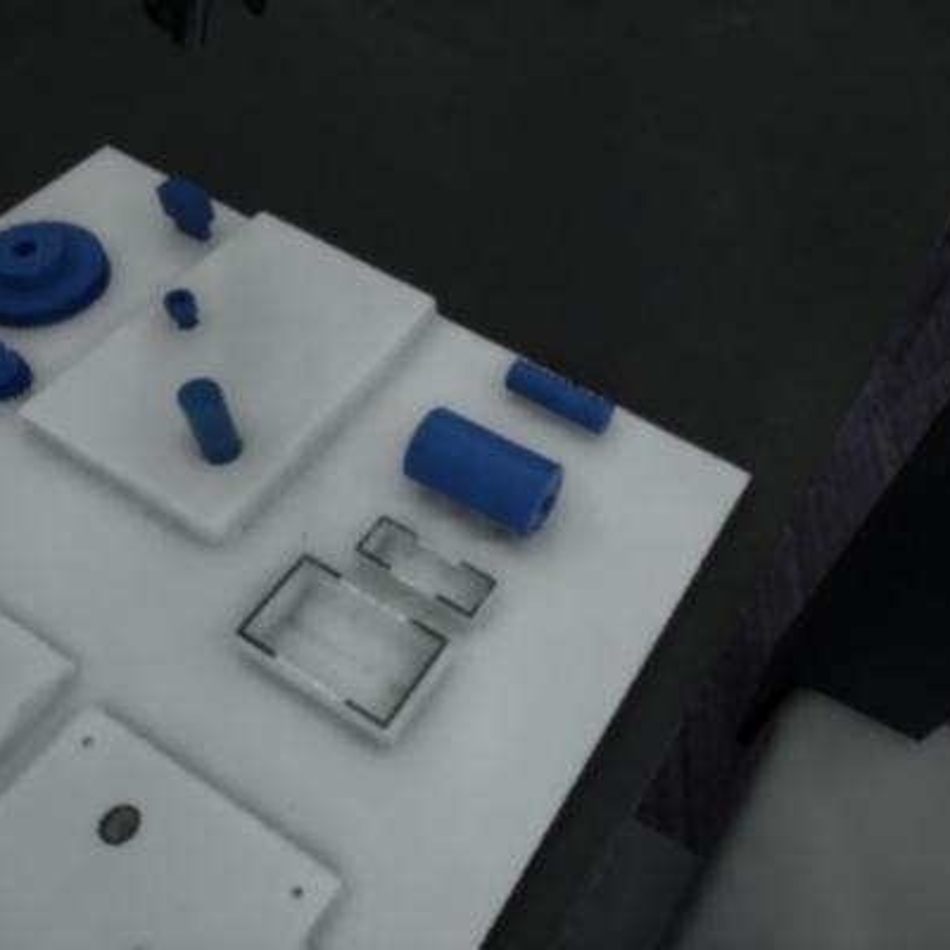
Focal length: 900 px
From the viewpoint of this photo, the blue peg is 13.2 in away.
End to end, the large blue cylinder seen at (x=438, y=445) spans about 2.4 in.
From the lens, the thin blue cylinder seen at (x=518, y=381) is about 15.8 in away.
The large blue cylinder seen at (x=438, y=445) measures 1.3 in across.
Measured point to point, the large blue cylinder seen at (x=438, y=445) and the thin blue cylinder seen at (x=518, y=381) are 2.5 in apart.
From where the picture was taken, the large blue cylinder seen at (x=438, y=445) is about 14.0 in away.
